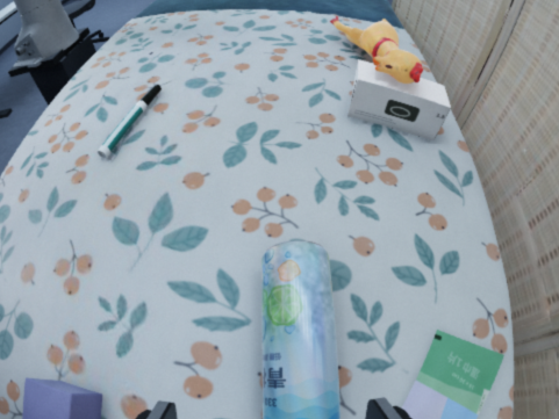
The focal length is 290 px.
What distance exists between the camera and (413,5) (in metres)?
0.64

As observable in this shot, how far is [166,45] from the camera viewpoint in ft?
1.62

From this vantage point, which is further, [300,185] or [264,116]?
[264,116]

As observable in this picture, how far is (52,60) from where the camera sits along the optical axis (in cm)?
48.2

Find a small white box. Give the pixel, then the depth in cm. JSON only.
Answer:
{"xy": [407, 114], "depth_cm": 34.4}

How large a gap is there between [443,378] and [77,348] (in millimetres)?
341

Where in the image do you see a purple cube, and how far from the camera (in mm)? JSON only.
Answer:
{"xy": [71, 406], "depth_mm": 141}

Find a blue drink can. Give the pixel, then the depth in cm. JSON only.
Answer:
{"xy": [308, 360], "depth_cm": 17.2}

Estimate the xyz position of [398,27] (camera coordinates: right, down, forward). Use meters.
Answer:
(0.302, -0.452, 0.589)

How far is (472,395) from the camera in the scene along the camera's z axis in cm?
19.4

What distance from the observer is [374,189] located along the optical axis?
315mm

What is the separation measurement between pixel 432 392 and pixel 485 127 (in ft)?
1.71

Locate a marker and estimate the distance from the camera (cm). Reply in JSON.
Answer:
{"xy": [113, 139], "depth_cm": 32.8}

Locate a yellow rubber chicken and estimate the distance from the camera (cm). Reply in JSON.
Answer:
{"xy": [373, 36], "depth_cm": 40.3}

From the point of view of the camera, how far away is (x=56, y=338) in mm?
209

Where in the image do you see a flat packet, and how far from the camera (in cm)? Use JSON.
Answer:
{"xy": [445, 394], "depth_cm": 19.7}

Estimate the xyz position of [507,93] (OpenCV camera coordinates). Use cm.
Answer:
(42.9, -21.6, 40.0)

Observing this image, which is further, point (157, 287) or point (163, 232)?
point (163, 232)

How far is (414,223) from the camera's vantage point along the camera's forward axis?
294 millimetres

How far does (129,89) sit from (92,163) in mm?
162

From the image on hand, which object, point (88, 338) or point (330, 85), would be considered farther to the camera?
point (330, 85)

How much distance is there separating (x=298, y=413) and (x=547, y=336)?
45.6 centimetres

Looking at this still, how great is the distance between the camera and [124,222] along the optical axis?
0.28m
